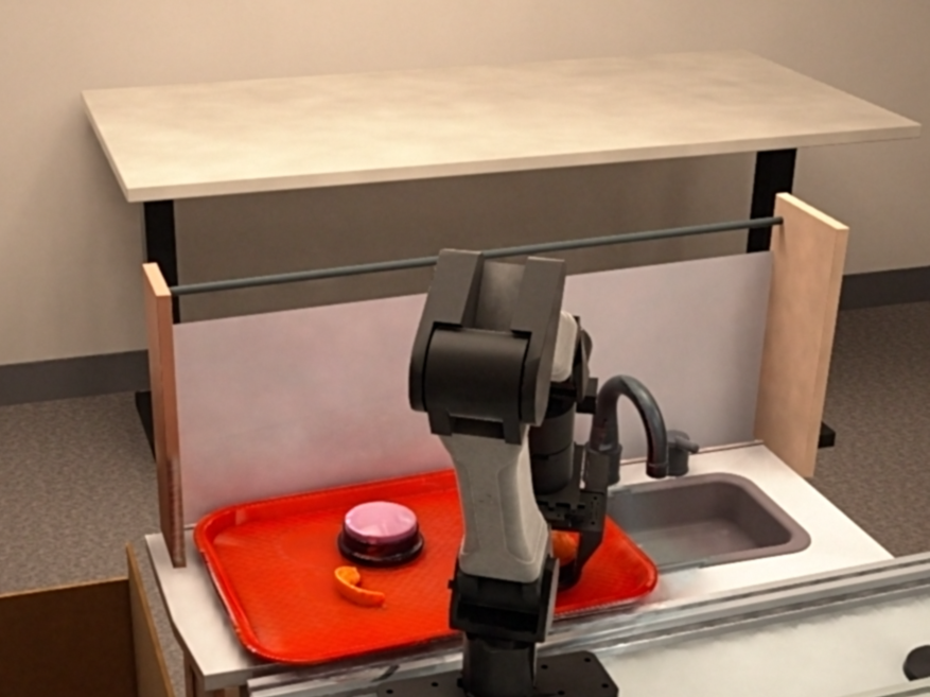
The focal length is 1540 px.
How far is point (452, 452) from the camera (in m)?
1.114
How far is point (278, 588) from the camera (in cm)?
147.7
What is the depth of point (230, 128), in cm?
305.0
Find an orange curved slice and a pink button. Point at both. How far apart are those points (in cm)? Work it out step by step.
Orange curved slice: at (345, 584), depth ≈ 145.3 cm
Pink button: at (367, 543), depth ≈ 150.3 cm
Difference across the image ≈ 3.9 cm
Depth difference = 150.3 - 145.3 = 5.0 cm
Distance = sqrt(difference across the image^2 + depth difference^2) = sqrt(3.9^2 + 5.0^2) = 6.3 cm
